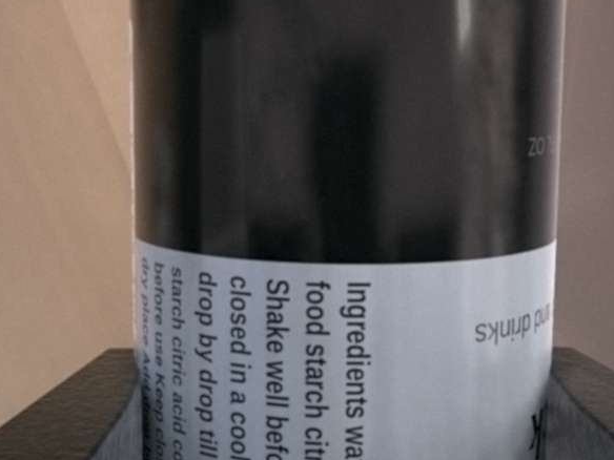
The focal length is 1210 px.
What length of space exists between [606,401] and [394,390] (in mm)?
17

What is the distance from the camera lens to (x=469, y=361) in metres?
0.089

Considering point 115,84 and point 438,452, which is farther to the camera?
point 115,84

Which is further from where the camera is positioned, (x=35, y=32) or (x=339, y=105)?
(x=35, y=32)

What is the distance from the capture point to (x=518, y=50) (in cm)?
8.8

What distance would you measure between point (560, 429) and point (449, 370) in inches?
0.50

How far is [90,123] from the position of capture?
19.6 centimetres

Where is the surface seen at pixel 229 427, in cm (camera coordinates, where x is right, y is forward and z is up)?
(-0.6, 8.9, -1.5)

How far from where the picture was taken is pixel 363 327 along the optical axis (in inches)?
3.38

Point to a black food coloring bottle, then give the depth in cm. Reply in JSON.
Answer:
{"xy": [390, 306], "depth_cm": 8.6}

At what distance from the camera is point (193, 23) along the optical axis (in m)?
0.087

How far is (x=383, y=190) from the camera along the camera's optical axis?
0.278 ft

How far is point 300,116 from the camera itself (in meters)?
0.084

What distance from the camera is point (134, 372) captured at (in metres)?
0.097

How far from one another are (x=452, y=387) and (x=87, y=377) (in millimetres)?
29

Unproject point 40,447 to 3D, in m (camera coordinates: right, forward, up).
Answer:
(-0.018, 0.081, -0.015)
